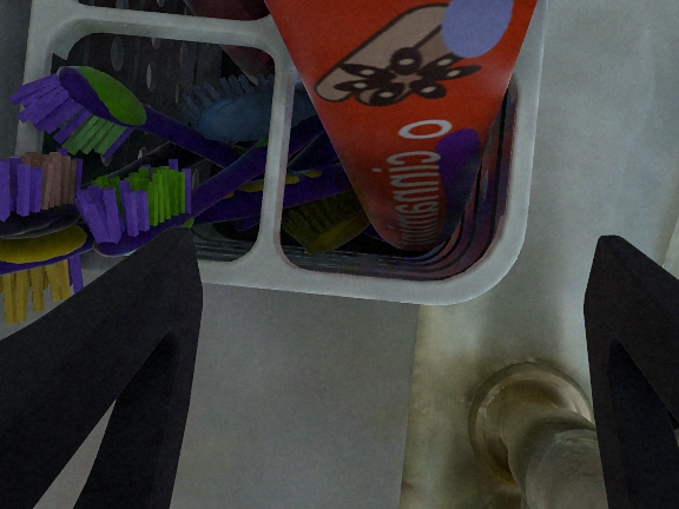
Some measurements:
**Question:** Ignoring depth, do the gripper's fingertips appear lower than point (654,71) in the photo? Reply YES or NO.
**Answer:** YES

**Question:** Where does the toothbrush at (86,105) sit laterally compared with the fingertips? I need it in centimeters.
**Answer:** 6.8 centimeters left

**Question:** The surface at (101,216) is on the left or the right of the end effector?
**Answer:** left

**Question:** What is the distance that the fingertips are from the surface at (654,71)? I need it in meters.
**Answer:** about 0.268 meters

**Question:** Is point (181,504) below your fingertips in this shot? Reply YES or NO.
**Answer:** YES

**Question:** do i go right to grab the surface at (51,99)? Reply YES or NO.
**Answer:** NO

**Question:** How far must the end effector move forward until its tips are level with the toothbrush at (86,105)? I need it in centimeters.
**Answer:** about 6.7 centimeters

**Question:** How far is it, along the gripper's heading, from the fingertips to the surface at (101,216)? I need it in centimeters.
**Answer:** about 3.9 centimeters

